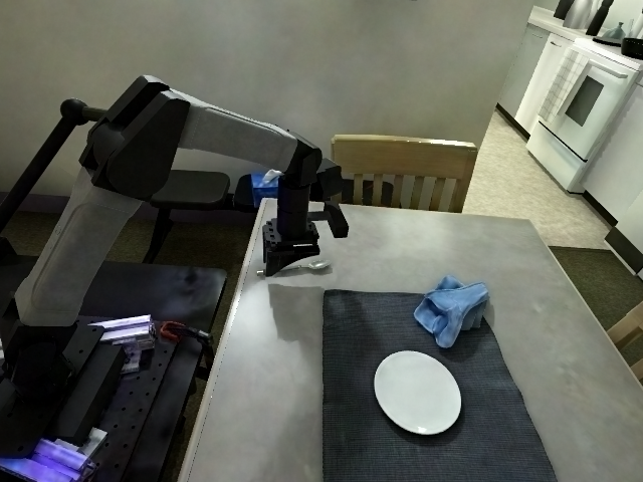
Query: If you measured from the camera, would the blue cloth seen at (x=452, y=312) or the chair seen at (x=355, y=148) be closer?
Result: blue cloth
Query: The white plate seen at (x=434, y=402) and the surface at (x=76, y=274): which one is nearer to the camera?
Result: surface at (x=76, y=274)
Query: I need to know which of the surface at (x=442, y=105) and the surface at (x=85, y=215) is farther from the camera.
Result: surface at (x=442, y=105)
Query: How far away does the surface at (x=364, y=99) sit from the point where this was shot, in mm? Number only.
Result: 1642
